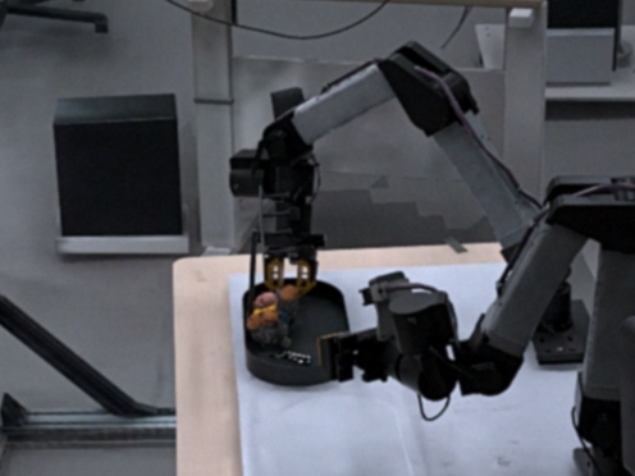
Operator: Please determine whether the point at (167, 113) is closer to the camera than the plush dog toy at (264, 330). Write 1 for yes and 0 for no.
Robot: 0
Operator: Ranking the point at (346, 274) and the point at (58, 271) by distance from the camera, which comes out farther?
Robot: The point at (58, 271) is the farther one.
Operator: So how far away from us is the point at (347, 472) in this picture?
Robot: Its depth is about 257 cm.
